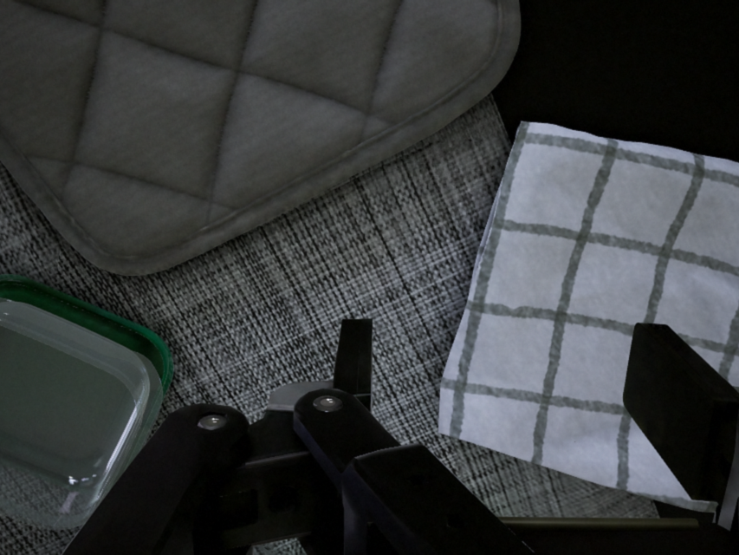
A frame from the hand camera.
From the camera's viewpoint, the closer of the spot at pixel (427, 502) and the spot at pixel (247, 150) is the spot at pixel (427, 502).
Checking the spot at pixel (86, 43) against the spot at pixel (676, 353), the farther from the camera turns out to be the spot at pixel (86, 43).
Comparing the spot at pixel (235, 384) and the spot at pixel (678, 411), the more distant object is the spot at pixel (235, 384).
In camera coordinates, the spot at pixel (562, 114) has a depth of 294 millimeters.
